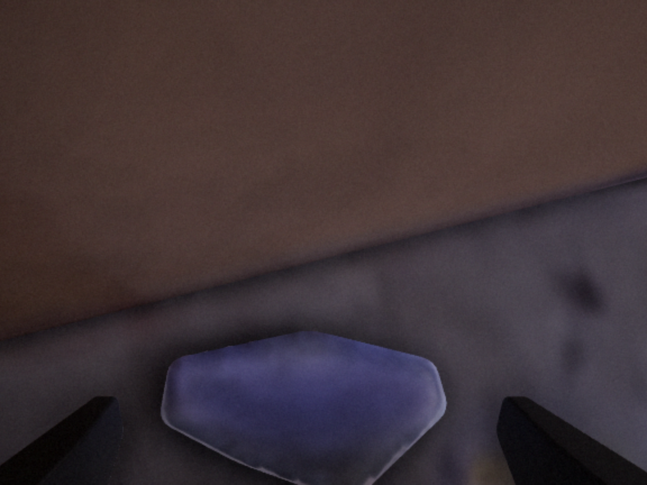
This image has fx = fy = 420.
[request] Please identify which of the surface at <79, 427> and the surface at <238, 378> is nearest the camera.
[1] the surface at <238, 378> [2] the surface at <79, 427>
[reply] 2
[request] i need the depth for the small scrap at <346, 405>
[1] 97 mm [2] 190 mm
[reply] 1
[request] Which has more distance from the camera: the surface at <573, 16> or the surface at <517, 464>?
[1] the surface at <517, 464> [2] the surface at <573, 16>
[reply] 1
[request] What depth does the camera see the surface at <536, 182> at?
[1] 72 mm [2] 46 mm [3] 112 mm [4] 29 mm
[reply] 3
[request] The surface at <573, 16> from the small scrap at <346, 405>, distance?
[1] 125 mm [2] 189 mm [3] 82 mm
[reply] 3
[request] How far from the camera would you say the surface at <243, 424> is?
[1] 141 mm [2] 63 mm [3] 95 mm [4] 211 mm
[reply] 3
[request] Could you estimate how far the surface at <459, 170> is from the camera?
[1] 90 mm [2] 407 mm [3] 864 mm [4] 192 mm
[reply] 1
